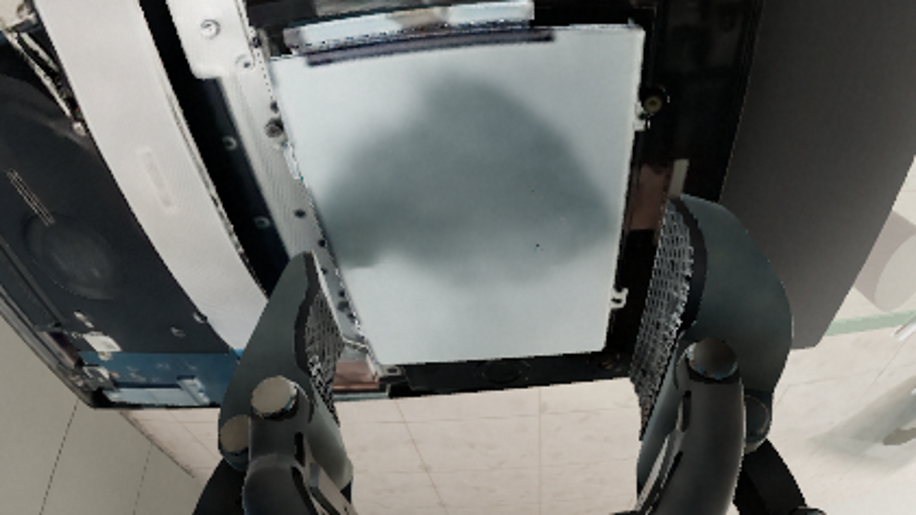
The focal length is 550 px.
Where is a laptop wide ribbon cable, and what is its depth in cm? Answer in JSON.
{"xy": [81, 7], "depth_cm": 7.7}
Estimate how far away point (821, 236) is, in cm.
15.9
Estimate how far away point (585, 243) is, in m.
0.136
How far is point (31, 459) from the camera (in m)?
1.195
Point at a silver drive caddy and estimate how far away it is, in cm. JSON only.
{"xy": [517, 195], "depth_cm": 12.3}
